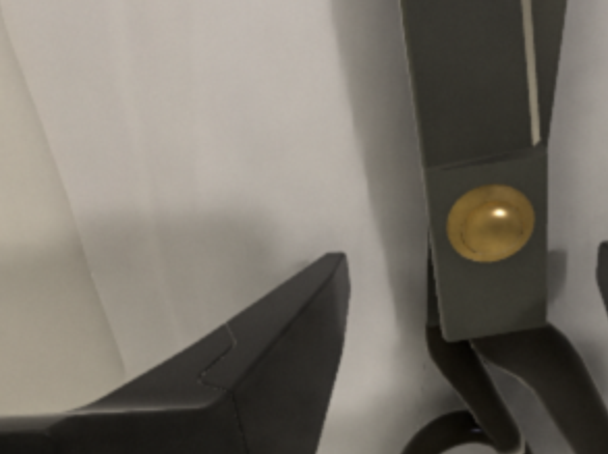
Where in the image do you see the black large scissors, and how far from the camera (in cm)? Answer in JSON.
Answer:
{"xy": [496, 54], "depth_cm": 7.6}

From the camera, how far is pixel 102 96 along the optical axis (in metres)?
0.119

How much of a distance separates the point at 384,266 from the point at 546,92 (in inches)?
2.33

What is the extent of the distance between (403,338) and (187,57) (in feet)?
0.284

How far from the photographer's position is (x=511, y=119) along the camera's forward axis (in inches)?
3.20

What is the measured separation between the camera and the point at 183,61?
10.9 centimetres

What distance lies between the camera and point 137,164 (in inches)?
4.92

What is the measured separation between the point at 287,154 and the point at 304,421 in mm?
56

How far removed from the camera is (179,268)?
0.137 m

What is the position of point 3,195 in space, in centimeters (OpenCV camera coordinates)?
(-6.9, -0.9, 14.2)

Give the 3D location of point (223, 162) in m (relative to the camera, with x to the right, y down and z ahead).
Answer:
(-0.016, -0.016, 0.118)

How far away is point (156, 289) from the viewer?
0.142 metres

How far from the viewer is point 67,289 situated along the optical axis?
0.502 ft

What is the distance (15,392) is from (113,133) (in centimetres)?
9.6

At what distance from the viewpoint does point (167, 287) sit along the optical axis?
0.141 m
